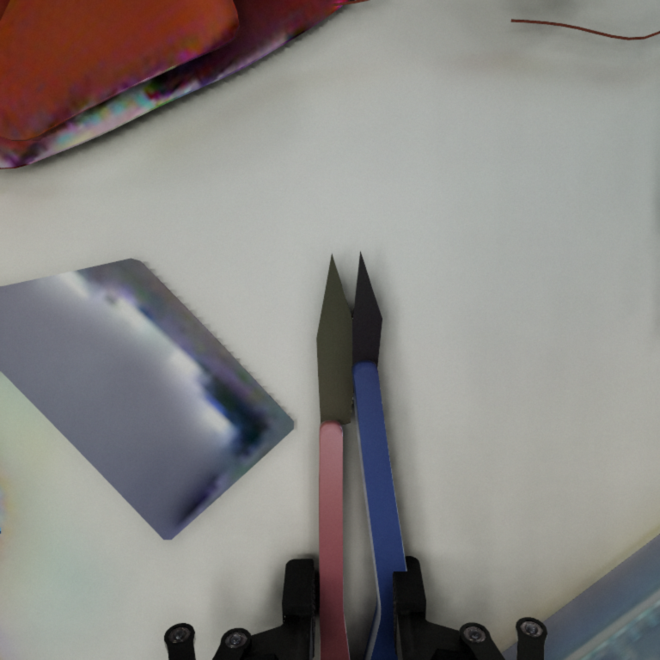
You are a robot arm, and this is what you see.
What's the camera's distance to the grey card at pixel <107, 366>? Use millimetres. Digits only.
181

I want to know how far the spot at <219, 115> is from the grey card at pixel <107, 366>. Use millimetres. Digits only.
81

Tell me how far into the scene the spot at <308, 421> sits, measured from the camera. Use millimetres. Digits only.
182

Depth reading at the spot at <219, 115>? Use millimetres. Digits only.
184

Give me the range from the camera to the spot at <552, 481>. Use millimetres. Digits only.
181

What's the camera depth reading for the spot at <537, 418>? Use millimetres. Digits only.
181

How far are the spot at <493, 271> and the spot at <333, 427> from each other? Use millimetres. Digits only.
65

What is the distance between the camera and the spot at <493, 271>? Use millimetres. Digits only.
182

